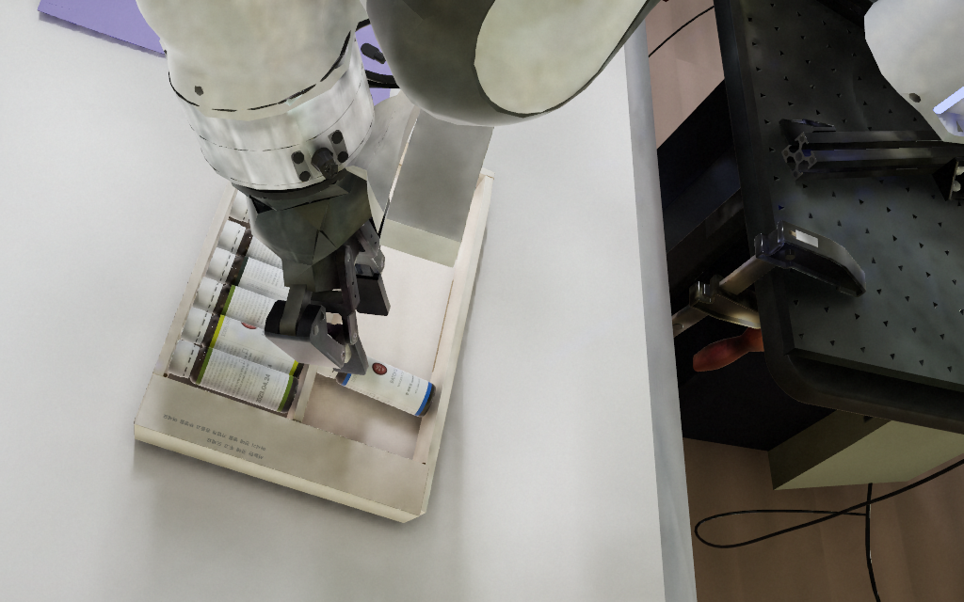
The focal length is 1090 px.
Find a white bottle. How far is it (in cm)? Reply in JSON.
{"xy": [413, 392], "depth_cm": 71.3}
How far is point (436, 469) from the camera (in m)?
0.72
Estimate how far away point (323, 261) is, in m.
0.58
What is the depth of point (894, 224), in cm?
95.5
